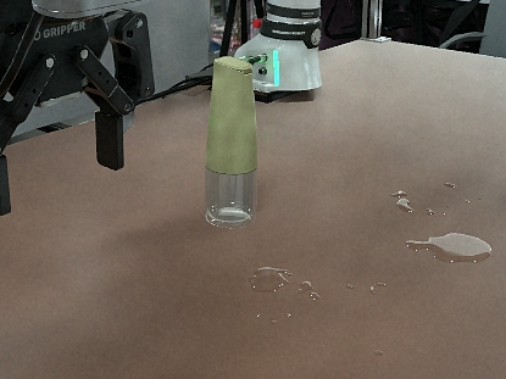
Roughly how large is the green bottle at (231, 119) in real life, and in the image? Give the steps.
Physical span ≈ 23.5 cm
Opposite edges: (231, 56), (231, 227)
Apparent span = 227 − 56 = 171 px
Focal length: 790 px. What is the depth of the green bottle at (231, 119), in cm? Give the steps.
Distance from the camera = focal length × physical span ÷ apparent span = 790 × 23.5 ÷ 171 = 108.6 cm
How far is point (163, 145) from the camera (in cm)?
141.4
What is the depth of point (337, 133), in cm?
148.0
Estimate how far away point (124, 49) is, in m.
0.527
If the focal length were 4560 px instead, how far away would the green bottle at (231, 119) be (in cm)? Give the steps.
Distance from the camera = focal length × physical span ÷ apparent span = 4560 × 23.5 ÷ 171 = 626.7 cm
